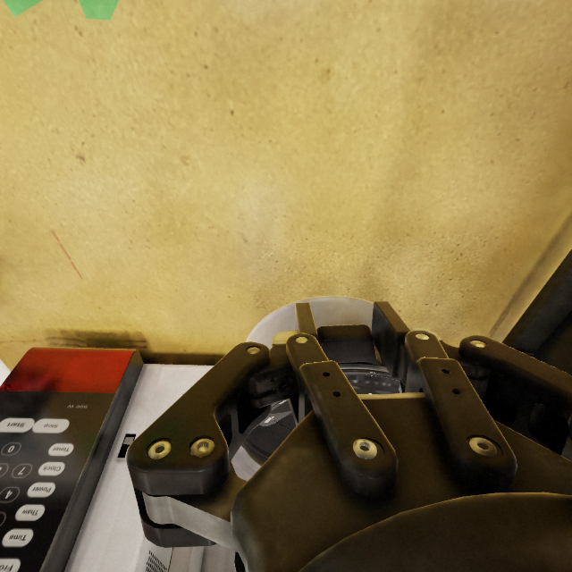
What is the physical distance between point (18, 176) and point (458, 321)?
0.395 m

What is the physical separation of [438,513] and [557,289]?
29.8 cm

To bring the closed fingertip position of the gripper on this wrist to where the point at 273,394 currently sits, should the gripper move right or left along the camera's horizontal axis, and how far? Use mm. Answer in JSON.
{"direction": "left", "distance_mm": 33}

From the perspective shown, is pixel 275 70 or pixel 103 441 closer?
pixel 275 70

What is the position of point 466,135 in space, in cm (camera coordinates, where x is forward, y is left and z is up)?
(21.7, -11.9, 9.9)

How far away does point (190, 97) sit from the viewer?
0.662 ft

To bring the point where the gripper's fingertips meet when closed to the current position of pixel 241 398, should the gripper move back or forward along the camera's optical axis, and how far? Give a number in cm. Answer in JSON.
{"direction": "back", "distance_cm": 4.5}

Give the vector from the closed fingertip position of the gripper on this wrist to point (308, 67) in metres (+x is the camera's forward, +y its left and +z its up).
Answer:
(0.020, 0.015, 0.144)

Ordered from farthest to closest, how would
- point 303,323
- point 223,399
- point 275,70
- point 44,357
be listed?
point 44,357, point 275,70, point 303,323, point 223,399

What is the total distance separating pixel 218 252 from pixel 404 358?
189 millimetres

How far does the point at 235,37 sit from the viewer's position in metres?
0.183

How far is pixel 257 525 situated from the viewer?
0.206ft

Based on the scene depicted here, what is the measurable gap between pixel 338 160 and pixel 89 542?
0.316 m

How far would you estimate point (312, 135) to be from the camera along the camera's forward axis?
216mm

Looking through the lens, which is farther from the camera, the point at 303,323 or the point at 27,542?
the point at 27,542

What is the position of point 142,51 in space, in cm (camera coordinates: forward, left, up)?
(18.6, 8.1, 13.3)

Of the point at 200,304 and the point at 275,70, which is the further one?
the point at 200,304

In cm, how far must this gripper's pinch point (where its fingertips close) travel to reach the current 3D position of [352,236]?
11.4

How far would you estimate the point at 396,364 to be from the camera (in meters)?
0.138

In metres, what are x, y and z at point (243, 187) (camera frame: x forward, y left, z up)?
(0.239, 0.031, 0.072)

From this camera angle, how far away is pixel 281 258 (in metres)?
0.282

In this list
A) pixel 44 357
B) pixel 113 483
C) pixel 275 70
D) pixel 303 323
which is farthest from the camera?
pixel 44 357

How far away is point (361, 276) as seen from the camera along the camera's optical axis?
11.62 inches

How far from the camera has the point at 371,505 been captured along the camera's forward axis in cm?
6.6

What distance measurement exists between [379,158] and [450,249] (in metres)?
0.106

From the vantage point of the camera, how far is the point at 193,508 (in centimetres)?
7.3

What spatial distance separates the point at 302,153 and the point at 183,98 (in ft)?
0.266
